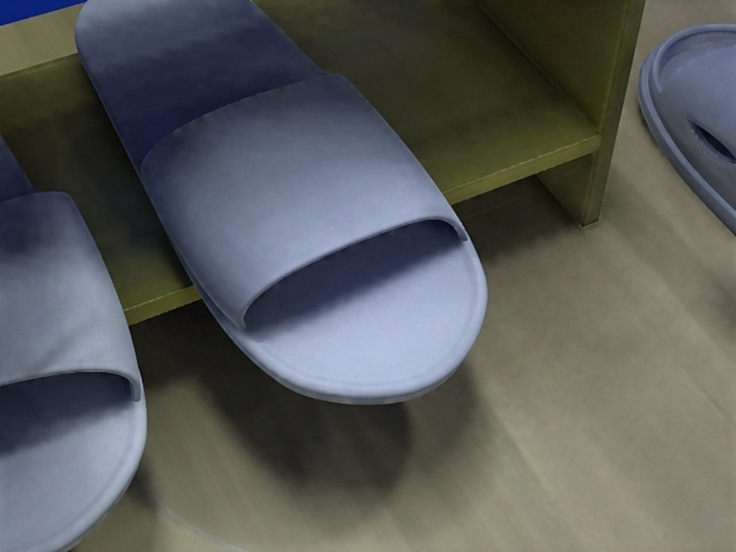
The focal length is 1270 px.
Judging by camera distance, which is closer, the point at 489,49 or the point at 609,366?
the point at 609,366

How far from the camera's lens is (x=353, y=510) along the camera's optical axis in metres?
0.480

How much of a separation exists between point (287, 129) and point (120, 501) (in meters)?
0.154

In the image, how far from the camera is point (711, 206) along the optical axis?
58.2 cm

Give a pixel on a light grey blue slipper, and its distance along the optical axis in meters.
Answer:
[211, 132], 0.455 meters

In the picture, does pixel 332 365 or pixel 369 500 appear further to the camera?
pixel 369 500

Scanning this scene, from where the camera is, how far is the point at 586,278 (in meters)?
0.558

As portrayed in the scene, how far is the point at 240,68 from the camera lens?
543mm

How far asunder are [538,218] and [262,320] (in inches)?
6.95

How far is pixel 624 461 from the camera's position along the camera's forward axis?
495 mm

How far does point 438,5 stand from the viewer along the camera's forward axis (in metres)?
0.592

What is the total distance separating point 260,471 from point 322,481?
0.97 inches

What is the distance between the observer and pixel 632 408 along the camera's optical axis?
0.511 metres

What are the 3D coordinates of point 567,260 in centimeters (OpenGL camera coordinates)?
(8.9, 0.7, -56.5)

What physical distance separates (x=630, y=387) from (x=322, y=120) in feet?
0.554

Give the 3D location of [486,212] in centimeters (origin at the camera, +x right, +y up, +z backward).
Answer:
(5.4, 2.9, -58.4)

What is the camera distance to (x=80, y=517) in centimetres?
40.1
